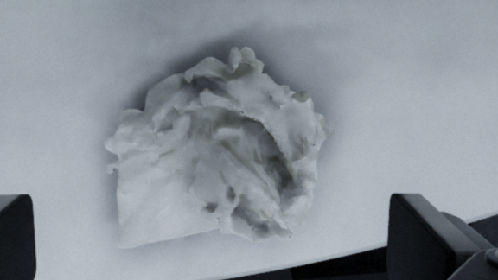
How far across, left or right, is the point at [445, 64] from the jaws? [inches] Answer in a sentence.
I'd say 2.9 inches right.

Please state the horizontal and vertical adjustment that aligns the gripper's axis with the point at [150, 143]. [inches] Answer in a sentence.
Move 0.8 inches left and 0.5 inches up.

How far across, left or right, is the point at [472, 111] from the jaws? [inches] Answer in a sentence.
I'd say 3.3 inches right.

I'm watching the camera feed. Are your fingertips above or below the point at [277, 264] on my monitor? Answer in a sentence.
In the 2D image, the fingertips are above the point at [277, 264].

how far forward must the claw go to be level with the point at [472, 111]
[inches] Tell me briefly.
About 1.7 inches.

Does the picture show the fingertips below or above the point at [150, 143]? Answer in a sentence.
The fingertips appear below the point at [150, 143] in the picture.

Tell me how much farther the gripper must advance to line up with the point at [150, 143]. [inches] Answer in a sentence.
The point at [150, 143] is 1.0 inches ahead.

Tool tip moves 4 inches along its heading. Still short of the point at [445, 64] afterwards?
Nope.

